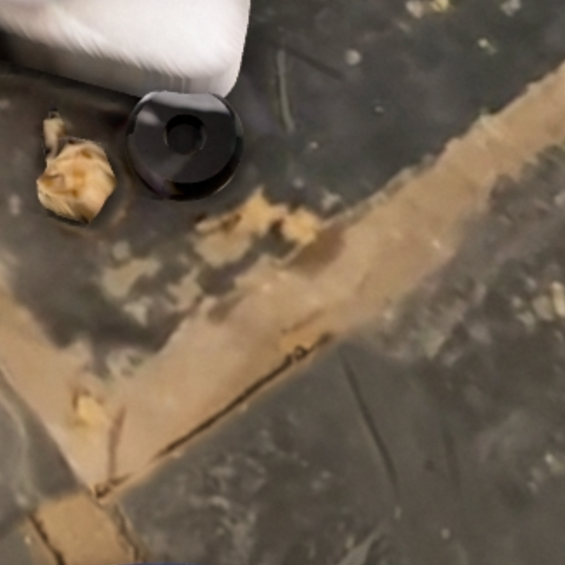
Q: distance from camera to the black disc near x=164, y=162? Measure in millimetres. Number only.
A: 481
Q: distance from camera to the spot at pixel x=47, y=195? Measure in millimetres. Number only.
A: 468
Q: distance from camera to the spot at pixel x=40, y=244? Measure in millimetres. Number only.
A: 481
